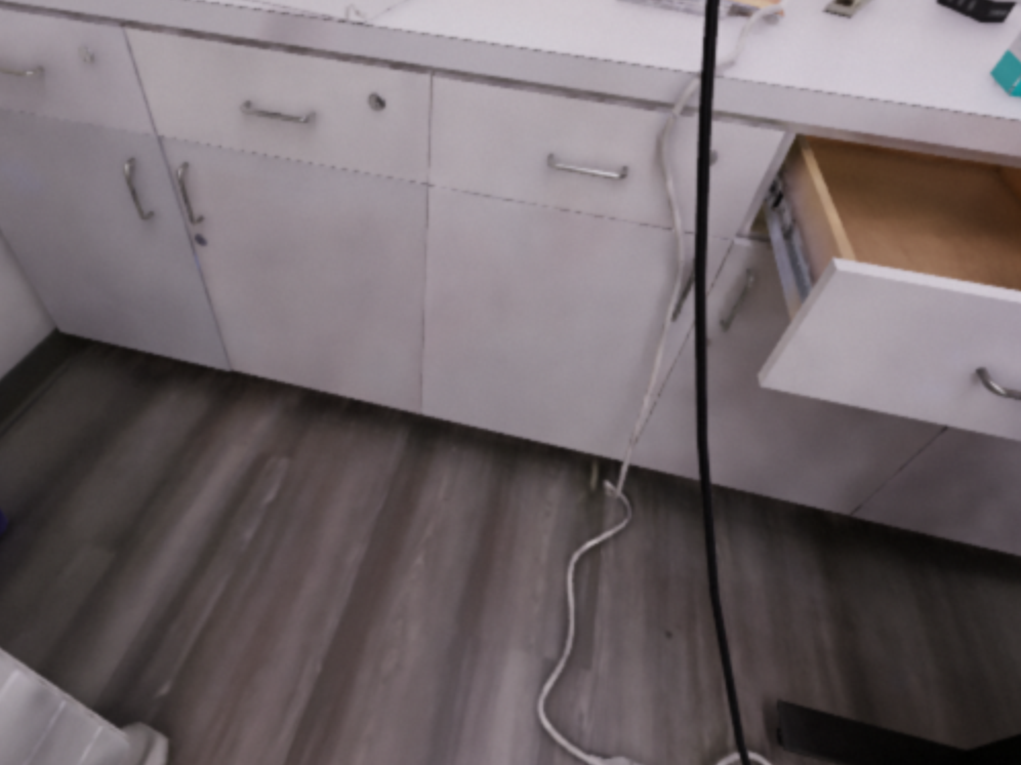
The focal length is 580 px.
Judging by the image, how wide do you think the drawer at [212, 81] is?
A. 2.8 inches B. 6.6 inches C. 4.3 inches D. 1.9 inches
B.

Can you tell how far the drawer at [212, 81] is from the camera?
A. 53.8 inches B. 33.4 inches
B.

The drawer at [212, 81] is how far from the cabinet door at [54, 208]?
A. 10.4 inches B. 36.0 inches C. 5.6 inches D. 19.3 inches
D.

How far is the cabinet door at [54, 208] from where the picture was taken?
A. 43.5 inches B. 23.4 inches
A.

